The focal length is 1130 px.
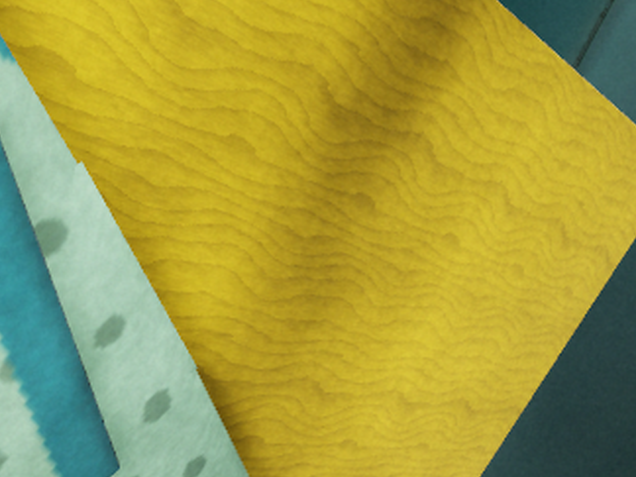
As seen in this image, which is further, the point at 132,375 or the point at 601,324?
the point at 601,324

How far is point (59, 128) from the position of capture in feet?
0.696

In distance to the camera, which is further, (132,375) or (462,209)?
(462,209)

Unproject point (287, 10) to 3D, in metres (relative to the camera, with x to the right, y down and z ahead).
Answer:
(-0.007, -0.049, 0.246)

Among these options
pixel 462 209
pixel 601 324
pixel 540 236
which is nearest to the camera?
pixel 462 209

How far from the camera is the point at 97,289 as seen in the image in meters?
0.231

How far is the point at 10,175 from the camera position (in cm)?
19.0

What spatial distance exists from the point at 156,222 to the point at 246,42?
0.044m

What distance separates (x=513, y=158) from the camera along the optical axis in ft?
1.217

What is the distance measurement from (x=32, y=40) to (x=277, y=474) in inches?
8.04

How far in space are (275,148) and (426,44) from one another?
5.4 cm

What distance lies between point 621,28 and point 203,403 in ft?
1.268

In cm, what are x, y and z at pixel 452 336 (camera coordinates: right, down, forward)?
(4.8, 3.6, 41.2)

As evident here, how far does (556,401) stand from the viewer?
63.9 centimetres

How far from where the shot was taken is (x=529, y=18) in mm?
541

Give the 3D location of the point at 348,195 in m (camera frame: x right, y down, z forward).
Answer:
(0.008, -0.012, 0.305)

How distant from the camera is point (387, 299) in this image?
357 millimetres

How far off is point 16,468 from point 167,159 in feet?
0.240

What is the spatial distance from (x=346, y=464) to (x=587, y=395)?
267 mm

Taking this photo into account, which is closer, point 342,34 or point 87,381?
point 87,381

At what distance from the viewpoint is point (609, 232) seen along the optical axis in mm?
480

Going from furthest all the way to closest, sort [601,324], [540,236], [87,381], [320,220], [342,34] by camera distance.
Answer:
[601,324], [540,236], [320,220], [342,34], [87,381]

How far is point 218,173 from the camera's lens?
0.844 feet
